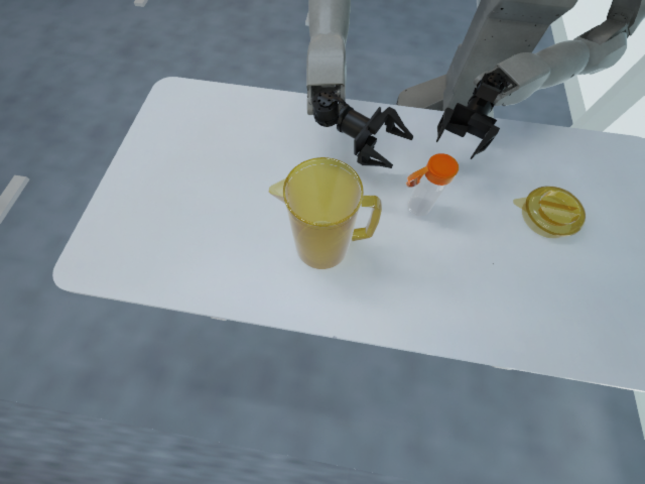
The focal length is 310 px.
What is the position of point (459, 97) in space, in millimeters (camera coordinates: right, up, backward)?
(518, 548, -1163)

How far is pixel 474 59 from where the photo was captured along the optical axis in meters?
1.028

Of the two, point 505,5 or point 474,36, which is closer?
point 505,5

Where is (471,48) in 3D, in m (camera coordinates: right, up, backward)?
(0.490, 0.636, -1.011)

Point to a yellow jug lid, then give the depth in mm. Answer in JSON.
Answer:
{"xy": [557, 215], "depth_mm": 813}

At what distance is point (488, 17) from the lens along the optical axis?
0.912 meters

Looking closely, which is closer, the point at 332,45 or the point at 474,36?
the point at 332,45

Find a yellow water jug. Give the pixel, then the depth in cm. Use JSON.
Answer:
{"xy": [329, 205], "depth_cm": 75.7}

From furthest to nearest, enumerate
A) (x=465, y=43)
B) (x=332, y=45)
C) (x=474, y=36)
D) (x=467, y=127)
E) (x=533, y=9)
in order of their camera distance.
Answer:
(x=465, y=43)
(x=474, y=36)
(x=533, y=9)
(x=467, y=127)
(x=332, y=45)

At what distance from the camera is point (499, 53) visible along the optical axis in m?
0.997

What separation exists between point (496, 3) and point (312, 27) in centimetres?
53.9

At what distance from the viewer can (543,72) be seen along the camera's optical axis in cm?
78.4

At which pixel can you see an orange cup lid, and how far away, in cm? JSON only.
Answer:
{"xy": [437, 164], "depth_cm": 68.8}

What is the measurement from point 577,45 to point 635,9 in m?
0.172

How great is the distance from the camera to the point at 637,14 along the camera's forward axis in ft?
2.694

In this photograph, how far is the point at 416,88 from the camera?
1.553 metres

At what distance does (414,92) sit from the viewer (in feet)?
5.078

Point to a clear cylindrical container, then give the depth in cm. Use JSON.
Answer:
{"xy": [422, 204], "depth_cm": 78.5}

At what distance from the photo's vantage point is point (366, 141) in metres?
0.744

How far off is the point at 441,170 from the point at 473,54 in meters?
0.614

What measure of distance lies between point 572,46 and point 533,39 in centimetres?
15.6
